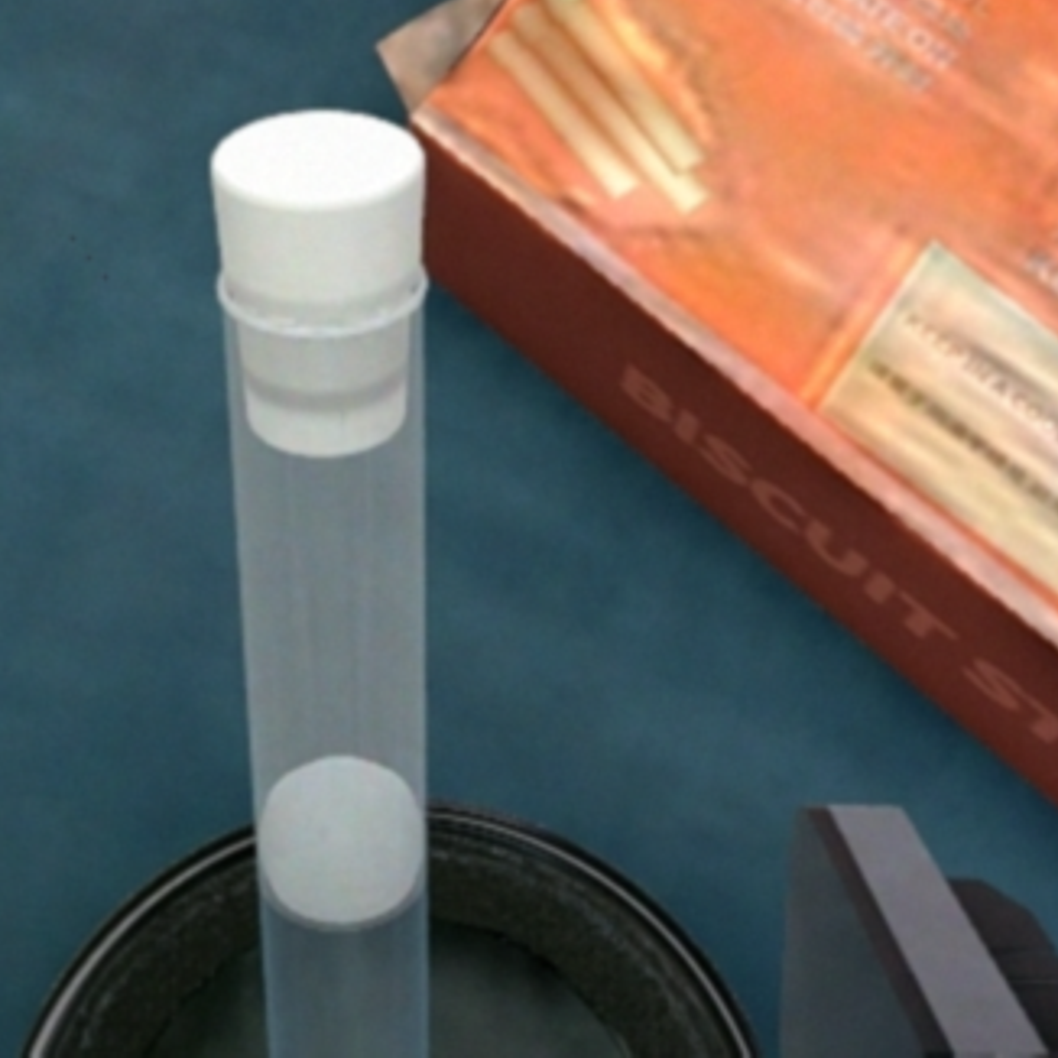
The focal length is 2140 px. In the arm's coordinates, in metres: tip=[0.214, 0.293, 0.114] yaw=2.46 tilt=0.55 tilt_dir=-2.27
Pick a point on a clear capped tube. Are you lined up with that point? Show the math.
Clear capped tube: at (345, 949)
Going straight down, the gripper lands at: (374, 1017)
Error right in the picture ≈ -0.004 m
Error up in the picture ≈ 0.006 m
Picture right, in the arm's axes = (cos(yaw), sin(yaw)) = (cos(2.46), sin(2.46)) = (-0.777, 0.630)
Picture up, in the arm's axes = (-sin(yaw), cos(yaw)) = (-0.630, -0.777)
Move = error right × picture right + error up × picture up = -0.004 × (-0.777, 0.630) + 0.006 × (-0.630, -0.777) = (-0.001, -0.007) m
New position = tip + move = (0.214, 0.293) + (-0.001, -0.007) = (0.213, 0.286) m
Length of the move = √((-0.001)² + (-0.007)²) = 0.007 m
Lined up (within 0.02 m)? 0.007 < 0.02, so yes
